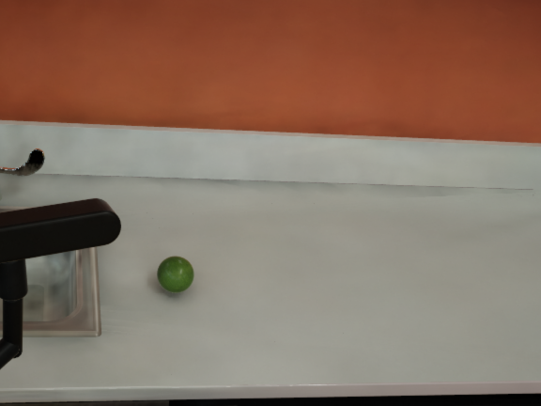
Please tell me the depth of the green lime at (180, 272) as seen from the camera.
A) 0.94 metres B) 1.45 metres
B) 1.45 metres
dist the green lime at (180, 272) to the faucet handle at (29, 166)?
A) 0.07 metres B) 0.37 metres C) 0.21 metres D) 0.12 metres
B) 0.37 metres
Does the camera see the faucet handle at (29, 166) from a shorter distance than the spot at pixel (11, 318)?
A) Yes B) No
B) No
